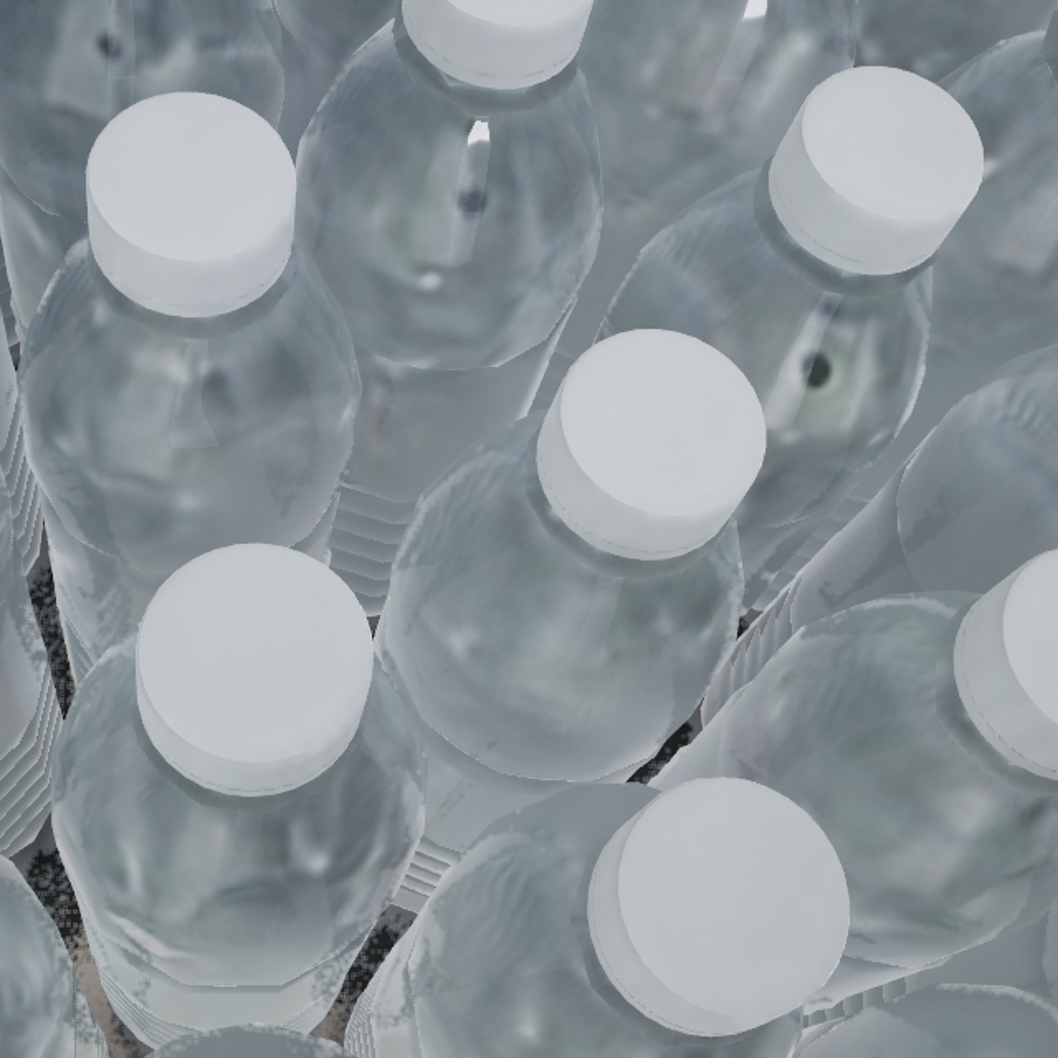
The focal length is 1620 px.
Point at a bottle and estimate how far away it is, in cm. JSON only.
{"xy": [176, 799], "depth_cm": 20.8}
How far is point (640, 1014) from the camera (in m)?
0.196
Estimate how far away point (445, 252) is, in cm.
26.7
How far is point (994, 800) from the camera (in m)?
0.221
